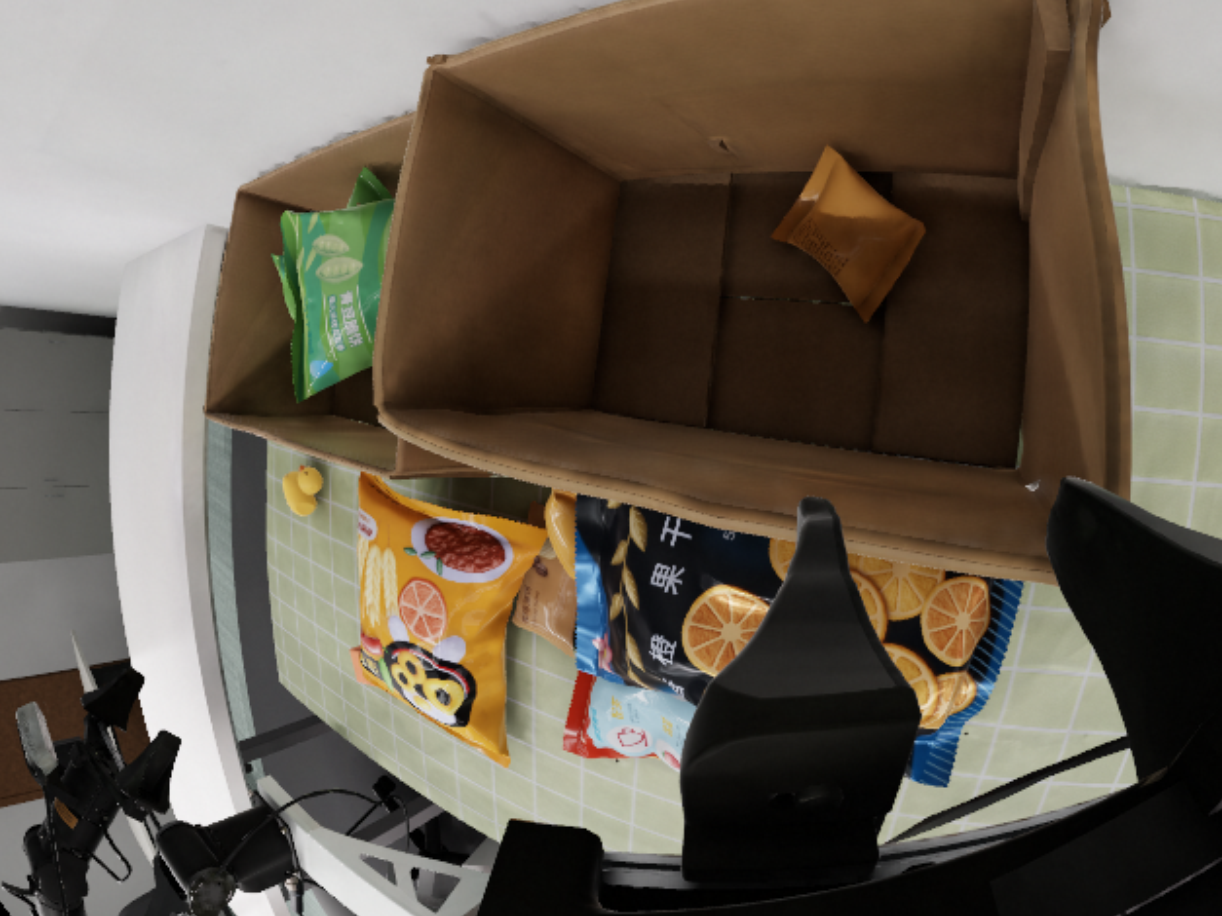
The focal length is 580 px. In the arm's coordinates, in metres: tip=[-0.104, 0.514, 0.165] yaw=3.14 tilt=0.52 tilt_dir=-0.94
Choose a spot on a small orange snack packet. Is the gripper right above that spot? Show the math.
Small orange snack packet: pixel (854, 223)
Spot straight below the gripper: (935, 461)
Error right in the picture: about -0.033 m
Error up in the picture: about 0.127 m
Picture right, in the arm's axes = (cos(yaw), sin(yaw)) = (cos(3.14), sin(3.14)) = (-1.000, 0.002)
Picture up, in the arm's axes = (-sin(yaw), cos(yaw)) = (-0.002, -1.000)
Move = error right * picture right + error up * picture up = -0.033 * (-1.000, 0.002) + 0.127 * (-0.002, -1.000) = (0.033, -0.127) m
Target = tip + move = (-0.104, 0.514) + (0.033, -0.127) = (-0.071, 0.387) m
Length of the move = sqrt(0.033^2 + (-0.127)^2) = 0.131 m
Lined up (within 0.02 m)? 0.131 >= 0.02, so no
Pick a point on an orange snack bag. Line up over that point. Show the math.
Orange snack bag: pixel (425, 642)
Spot straight below the gripper: (935, 461)
Error right in the picture: about -0.315 m
Error up in the picture: about -0.120 m
Picture right, in the arm's axes = (cos(yaw), sin(yaw)) = (cos(3.14), sin(3.14)) = (-1.000, 0.002)
Picture up, in the arm's axes = (-sin(yaw), cos(yaw)) = (-0.002, -1.000)
Move = error right * picture right + error up * picture up = -0.315 * (-1.000, 0.002) + (-0.120) * (-0.002, -1.000) = (0.315, 0.119) m
Target = tip + move = (-0.104, 0.514) + (0.315, 0.119) = (0.211, 0.633) m
Length of the move = sqrt(0.315^2 + 0.119^2) = 0.337 m
Already lined up (within 0.02 m)? 0.337 >= 0.02, so no
